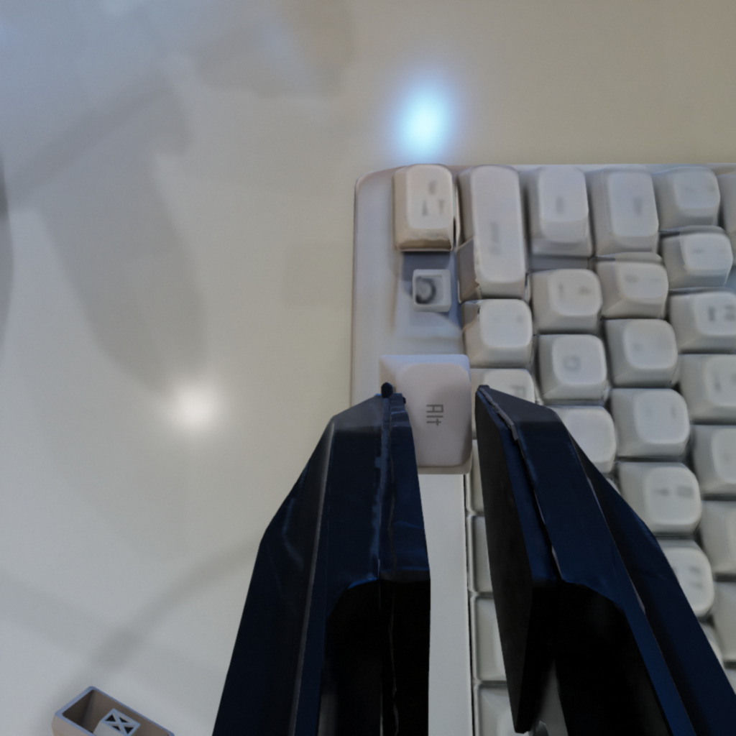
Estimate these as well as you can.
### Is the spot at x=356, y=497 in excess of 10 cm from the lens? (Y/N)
N

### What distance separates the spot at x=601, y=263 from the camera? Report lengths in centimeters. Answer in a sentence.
The depth is 15.7 cm.

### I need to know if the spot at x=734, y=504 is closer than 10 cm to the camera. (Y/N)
N

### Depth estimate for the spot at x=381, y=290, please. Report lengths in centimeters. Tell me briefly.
16.5 cm or so.

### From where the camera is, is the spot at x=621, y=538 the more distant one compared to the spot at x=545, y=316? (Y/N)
N

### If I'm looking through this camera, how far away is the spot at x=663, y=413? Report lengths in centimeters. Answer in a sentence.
It's 14.2 cm away.

